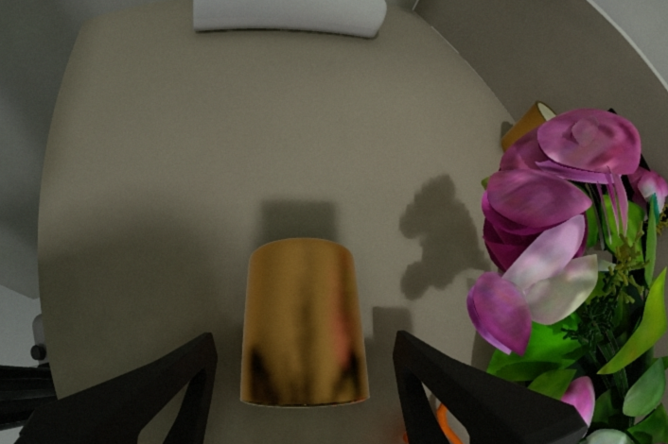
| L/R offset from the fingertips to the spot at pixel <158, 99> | left by 106 mm |
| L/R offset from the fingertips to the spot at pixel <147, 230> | left by 86 mm |
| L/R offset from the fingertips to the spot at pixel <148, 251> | left by 83 mm |
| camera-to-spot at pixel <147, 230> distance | 147 mm |
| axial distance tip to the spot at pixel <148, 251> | 42 mm |
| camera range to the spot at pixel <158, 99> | 180 mm |
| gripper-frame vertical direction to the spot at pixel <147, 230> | up |
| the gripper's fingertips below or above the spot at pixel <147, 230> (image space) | below |
